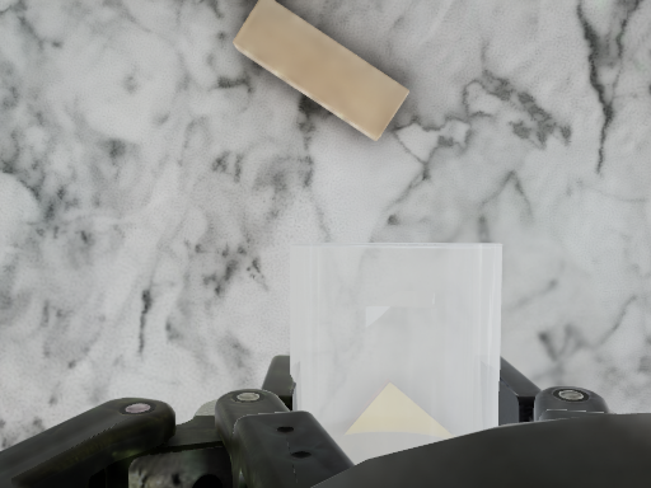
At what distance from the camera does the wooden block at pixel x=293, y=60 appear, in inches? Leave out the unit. 11.2
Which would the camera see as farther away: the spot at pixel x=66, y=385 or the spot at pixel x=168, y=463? spot at pixel x=66, y=385
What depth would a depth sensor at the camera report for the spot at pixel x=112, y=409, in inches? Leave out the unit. 4.4
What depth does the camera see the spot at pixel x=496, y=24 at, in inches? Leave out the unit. 11.7
